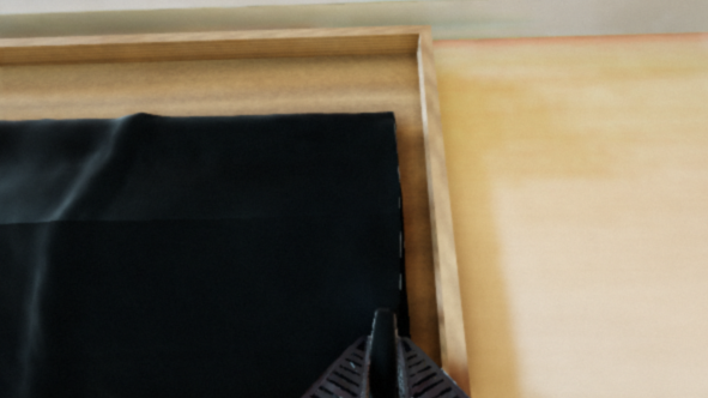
The wooden tray wall @ (189, 49) sideways from the fingers: how far? Answer in a sentence.
Answer: The sideways correction needed to align the end effector with the wooden tray wall @ (189, 49) is 138mm to the left.
So how far away from us is the wooden tray wall @ (189, 49) in this picture? Answer in a sentence.
Answer: By my estimate, the wooden tray wall @ (189, 49) is 198mm from the camera.
How much up-down offset separates the wooden tray wall @ (189, 49) from the TCP's approach line in the tool frame? Answer in a sentence.
Answer: The gripper-frame vertical offset from the gripper line to the wooden tray wall @ (189, 49) comes out to 113mm up.
